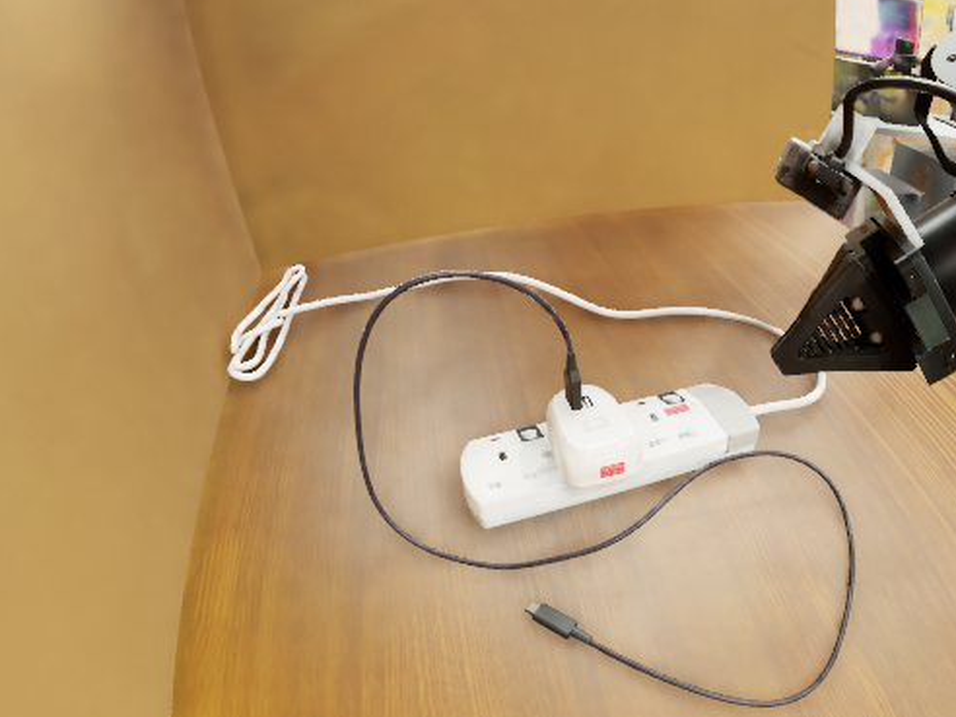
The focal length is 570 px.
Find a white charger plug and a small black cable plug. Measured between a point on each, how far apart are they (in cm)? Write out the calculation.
White charger plug: at (597, 455), depth ~ 32.4 cm
Small black cable plug: at (554, 616), depth ~ 30.4 cm
Offset across the image ~ 9.2 cm
Depth offset = 32.4 - 30.4 = 2.0 cm
Distance = sqrt(offset across the image**2 + depth offset**2) = sqrt(9.2**2 + 2.0**2) = 9.4 cm
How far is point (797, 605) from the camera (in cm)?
30.1
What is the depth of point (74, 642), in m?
0.206
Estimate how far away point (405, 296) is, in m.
0.592
